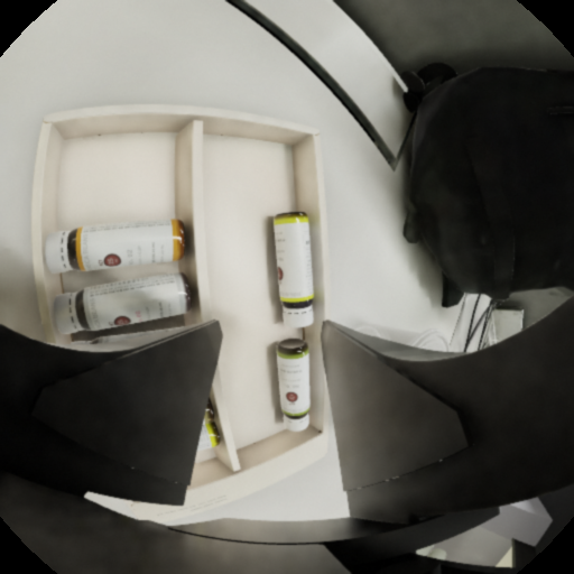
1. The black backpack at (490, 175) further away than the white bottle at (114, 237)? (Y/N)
Y
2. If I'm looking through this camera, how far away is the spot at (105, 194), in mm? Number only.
114
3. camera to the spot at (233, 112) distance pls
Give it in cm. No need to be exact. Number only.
12
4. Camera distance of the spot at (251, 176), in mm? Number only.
163
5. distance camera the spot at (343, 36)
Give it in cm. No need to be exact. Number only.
19
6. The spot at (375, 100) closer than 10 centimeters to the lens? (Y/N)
N
